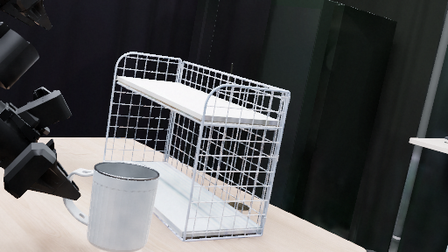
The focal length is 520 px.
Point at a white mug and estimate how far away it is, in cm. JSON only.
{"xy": [112, 180], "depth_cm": 64.1}
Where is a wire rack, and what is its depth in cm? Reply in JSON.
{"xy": [192, 213], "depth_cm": 90.4}
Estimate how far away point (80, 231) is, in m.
0.784
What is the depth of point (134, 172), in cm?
72.1
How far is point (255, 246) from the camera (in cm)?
85.1
